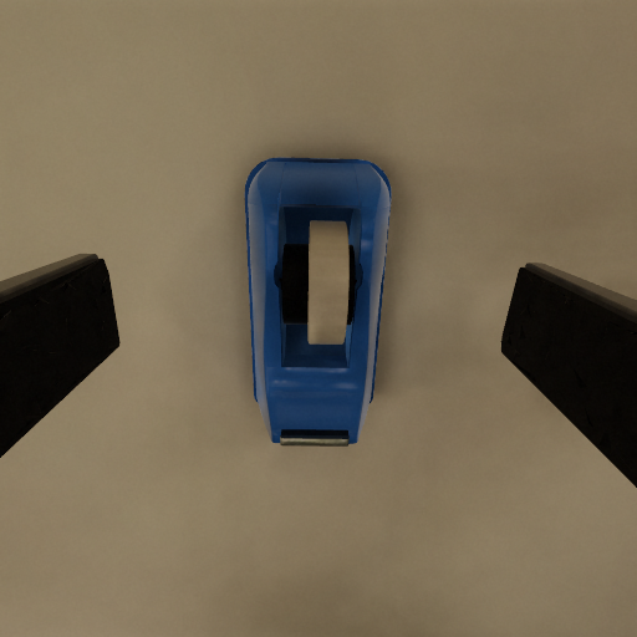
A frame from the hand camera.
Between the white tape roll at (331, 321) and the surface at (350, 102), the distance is 8.3 cm.
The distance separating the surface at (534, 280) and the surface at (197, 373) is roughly 14.5 cm.
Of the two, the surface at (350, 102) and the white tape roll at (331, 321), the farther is the surface at (350, 102).
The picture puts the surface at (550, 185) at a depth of 15.0 cm.
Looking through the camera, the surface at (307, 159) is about 13.6 cm away.
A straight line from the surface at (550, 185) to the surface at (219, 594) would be 28.4 cm long.
